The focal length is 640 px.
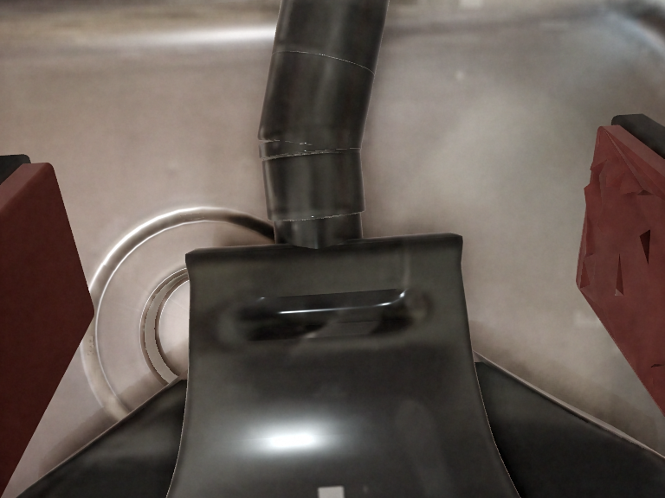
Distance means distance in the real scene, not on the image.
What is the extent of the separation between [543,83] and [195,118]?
146 millimetres

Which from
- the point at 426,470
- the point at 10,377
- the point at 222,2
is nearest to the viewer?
the point at 10,377

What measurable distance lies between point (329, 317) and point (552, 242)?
106 mm

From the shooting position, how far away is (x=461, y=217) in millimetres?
270

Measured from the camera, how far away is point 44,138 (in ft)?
0.89

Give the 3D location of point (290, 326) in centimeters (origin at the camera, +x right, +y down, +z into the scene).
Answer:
(-1.5, 2.7, 22.3)

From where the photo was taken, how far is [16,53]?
267 mm

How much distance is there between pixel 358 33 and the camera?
219mm

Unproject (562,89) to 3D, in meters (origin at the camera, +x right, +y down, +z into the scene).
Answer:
(0.096, -0.067, 0.268)

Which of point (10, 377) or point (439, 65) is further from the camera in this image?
point (439, 65)

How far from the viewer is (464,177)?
269 millimetres

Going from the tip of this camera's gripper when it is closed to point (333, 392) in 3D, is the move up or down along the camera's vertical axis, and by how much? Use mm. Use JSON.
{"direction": "down", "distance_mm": 51}

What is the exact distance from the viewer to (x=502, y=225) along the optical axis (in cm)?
26.9

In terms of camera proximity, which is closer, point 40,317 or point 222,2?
point 40,317

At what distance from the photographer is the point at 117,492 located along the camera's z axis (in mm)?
231

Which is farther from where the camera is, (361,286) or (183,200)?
(183,200)

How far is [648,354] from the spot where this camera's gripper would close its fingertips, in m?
0.04

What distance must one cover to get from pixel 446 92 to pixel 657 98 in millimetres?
88

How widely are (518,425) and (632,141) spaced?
0.18 m

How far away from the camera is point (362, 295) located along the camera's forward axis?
0.22 m

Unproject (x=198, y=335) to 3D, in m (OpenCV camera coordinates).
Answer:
(-0.045, 0.029, 0.218)

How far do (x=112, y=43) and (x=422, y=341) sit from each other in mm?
176

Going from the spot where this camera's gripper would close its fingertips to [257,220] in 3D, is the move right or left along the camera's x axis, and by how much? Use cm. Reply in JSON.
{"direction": "left", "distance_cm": 3.1}

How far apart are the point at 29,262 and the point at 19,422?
16 mm

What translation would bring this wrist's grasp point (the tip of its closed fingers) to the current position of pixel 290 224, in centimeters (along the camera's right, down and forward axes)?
(-1.4, -0.6, 15.1)

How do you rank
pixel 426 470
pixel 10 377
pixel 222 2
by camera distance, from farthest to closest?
1. pixel 222 2
2. pixel 426 470
3. pixel 10 377

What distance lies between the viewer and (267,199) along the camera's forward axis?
234mm
